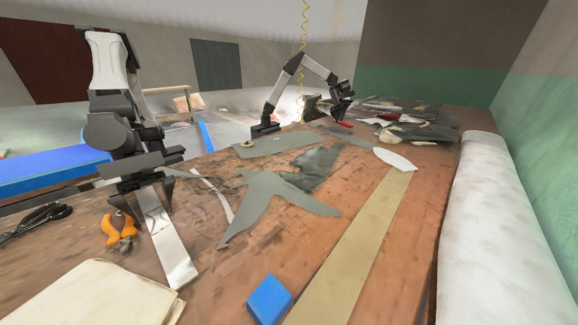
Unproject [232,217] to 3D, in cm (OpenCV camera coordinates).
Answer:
(-14.7, 14.5, 47.0)

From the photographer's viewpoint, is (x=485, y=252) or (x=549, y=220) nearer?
(x=485, y=252)

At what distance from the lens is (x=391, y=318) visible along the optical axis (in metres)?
0.295

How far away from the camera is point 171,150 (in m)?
0.792

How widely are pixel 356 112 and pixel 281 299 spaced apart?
158.2 cm

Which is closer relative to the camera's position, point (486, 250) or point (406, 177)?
point (486, 250)

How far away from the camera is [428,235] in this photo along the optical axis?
1.459ft

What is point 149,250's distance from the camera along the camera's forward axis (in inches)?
15.16

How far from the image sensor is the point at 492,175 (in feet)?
1.885

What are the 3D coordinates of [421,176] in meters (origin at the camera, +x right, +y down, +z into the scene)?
(0.506, 0.053, 0.685)

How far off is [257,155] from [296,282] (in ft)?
1.755

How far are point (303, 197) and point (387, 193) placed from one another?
27.2 cm

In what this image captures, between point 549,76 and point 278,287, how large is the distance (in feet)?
4.825

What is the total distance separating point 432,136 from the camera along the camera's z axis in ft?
3.176

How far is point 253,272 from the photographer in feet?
1.155

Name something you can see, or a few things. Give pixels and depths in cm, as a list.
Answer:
- large forked gray offcut (263, 184): 59.9 cm
- thin white curved strip (229, 216): 47.5 cm
- orange pliers (120, 246): 37.3 cm
- metal ruler (180, 274): 33.7 cm
- long beige strip (322, 308): 29.2 cm
- blue block (271, 310): 27.6 cm

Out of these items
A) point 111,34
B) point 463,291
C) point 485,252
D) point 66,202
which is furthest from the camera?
point 66,202

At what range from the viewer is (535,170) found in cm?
59.1
